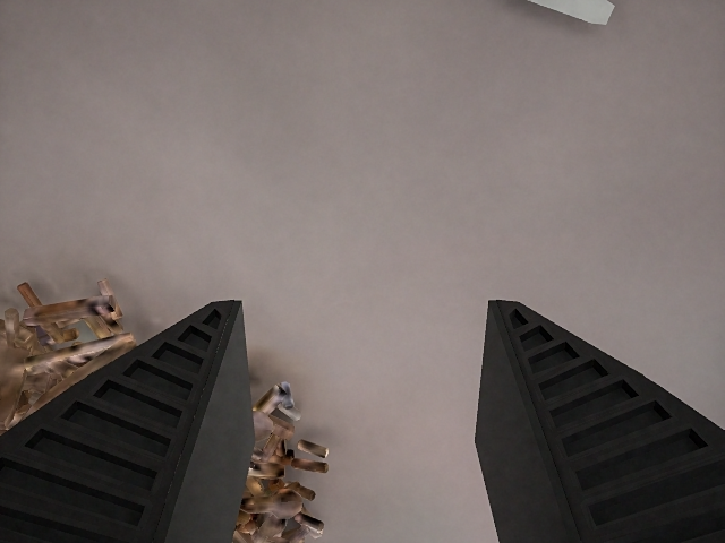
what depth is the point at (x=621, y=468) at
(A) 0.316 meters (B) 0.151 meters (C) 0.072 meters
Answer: (C) 0.072 meters
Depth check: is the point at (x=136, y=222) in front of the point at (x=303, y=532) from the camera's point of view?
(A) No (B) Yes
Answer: (B) Yes
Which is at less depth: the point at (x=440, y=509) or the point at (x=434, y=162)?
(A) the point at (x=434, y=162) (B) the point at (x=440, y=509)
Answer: (A) the point at (x=434, y=162)
